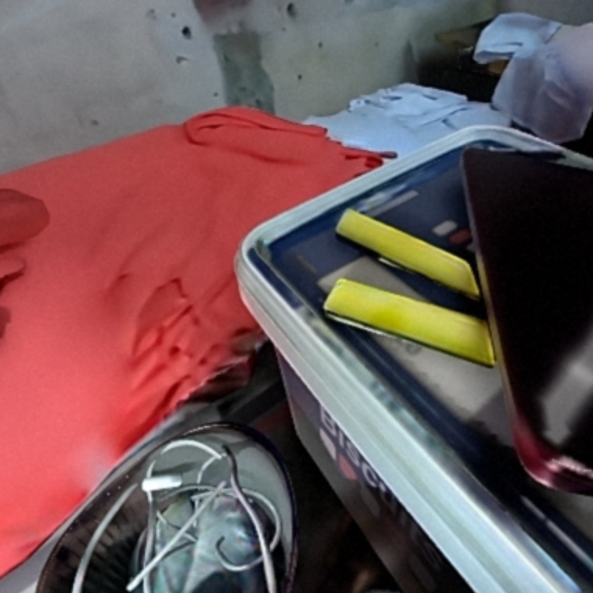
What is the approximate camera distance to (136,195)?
1.104 ft

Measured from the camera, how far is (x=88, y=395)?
0.25 meters

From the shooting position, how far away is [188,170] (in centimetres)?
35.4

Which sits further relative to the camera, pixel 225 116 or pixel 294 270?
pixel 225 116

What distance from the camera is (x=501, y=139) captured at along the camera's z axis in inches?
8.44

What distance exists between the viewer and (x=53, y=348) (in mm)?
270

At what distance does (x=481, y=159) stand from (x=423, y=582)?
6.71 inches

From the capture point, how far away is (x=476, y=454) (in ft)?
0.35

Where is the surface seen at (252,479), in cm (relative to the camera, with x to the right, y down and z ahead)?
(-1.8, 7.7, 19.5)

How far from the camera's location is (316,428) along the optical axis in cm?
19.3

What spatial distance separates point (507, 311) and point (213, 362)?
0.18 meters

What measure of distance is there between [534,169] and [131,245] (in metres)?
0.27

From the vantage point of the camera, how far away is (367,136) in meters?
0.77

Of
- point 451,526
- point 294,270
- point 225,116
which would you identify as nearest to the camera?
point 451,526

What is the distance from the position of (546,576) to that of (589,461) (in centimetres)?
2.3

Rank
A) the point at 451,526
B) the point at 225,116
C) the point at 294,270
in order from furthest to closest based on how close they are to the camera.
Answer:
the point at 225,116
the point at 294,270
the point at 451,526

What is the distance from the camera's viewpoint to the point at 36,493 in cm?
21.9

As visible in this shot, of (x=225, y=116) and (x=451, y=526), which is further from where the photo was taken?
(x=225, y=116)

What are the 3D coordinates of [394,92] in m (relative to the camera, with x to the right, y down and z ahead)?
(0.241, -0.507, 0.865)

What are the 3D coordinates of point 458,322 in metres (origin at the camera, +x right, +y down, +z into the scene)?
(0.054, 0.005, 0.127)

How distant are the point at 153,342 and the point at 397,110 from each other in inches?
32.40
